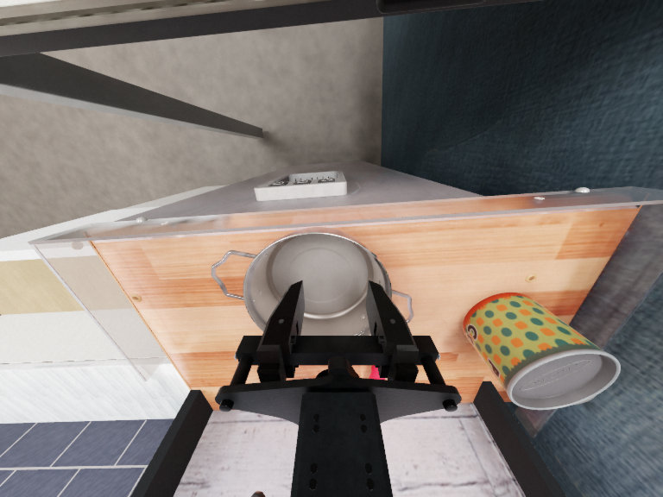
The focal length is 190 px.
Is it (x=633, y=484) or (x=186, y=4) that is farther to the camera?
(x=633, y=484)

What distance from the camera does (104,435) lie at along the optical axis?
1.016ft

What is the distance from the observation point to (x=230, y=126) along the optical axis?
60.8 cm

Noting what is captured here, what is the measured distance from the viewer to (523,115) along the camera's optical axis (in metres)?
0.23

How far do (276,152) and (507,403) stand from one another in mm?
1071

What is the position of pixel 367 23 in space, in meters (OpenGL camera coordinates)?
(0.135, 0.846, -0.731)

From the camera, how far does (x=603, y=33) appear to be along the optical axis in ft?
0.51

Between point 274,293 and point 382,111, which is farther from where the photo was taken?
point 382,111

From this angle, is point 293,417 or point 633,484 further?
point 633,484

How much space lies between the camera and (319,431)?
0.06m

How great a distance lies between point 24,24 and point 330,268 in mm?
219

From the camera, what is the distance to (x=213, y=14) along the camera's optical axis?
107mm

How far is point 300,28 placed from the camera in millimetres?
738

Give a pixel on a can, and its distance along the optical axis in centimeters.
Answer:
(545, 355), 12.8 centimeters

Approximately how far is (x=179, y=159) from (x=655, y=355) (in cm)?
136.1

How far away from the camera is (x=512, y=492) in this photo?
0.19 meters

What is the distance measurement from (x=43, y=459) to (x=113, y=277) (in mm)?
389

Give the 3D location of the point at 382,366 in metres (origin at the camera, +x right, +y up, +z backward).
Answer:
(0.026, -0.060, -0.100)
